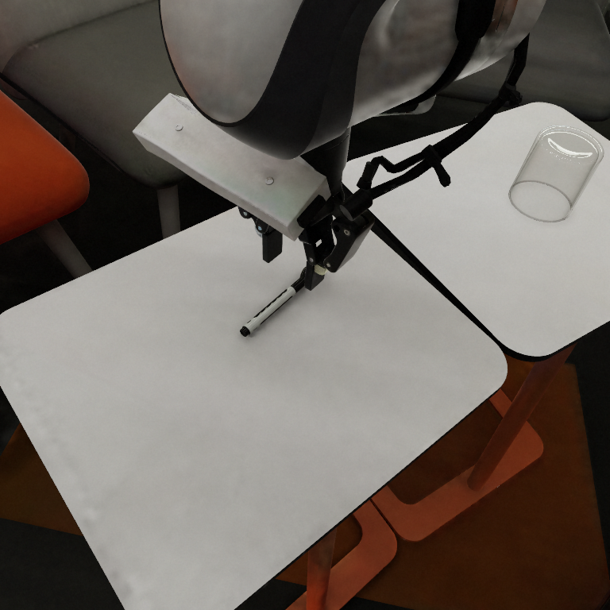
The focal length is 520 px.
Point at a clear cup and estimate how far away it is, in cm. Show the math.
Position in the image: (557, 175)
Endpoints: (525, 158), (585, 189)
Size in the image = √((585 - 525)² + (189 - 158)²) = 68 px
Actual size ≈ 7.7 cm
Depth = focal length · actual size / size in the image = 520 · 7.7 / 68 = 58.9 cm
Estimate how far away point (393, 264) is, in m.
0.591
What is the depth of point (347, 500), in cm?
42.4
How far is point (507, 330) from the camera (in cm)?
54.4
